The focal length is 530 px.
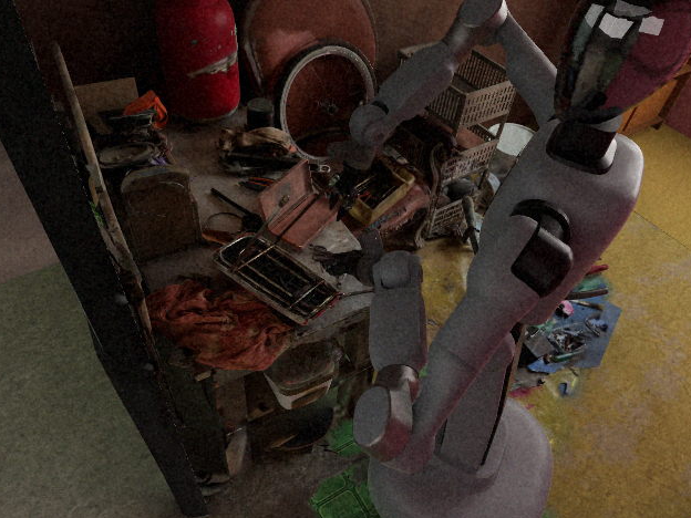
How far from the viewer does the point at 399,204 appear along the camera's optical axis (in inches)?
88.17

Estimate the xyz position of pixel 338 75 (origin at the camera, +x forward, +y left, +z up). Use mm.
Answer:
(2216, 29, 756)

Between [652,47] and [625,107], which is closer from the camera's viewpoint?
[652,47]

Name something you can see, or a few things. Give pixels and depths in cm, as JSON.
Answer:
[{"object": "yellow tool container", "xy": [388, 167], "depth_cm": 221.6}, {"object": "red gas cylinder", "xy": [200, 59], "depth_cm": 178.1}, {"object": "metal bike rack", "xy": [272, 281], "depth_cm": 139.6}, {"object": "dirty beige rag", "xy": [276, 136], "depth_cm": 186.6}]

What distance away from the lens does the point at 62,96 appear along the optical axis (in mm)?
1914

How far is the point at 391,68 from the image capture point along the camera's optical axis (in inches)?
101.25

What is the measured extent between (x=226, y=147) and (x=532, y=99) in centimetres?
105.3

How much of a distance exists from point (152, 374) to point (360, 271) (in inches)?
18.42

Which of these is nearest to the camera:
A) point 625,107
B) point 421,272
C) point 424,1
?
point 625,107

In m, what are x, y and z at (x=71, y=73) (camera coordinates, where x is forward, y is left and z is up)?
(1.877, 0.944, 0.638)

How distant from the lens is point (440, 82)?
1227mm

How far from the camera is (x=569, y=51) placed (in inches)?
30.63

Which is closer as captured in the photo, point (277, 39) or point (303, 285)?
point (303, 285)

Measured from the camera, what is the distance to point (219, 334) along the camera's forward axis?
4.257 feet

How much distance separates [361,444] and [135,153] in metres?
1.116

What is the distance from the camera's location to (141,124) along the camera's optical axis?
5.236 ft

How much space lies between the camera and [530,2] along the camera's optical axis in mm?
2740

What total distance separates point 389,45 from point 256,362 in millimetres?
1766
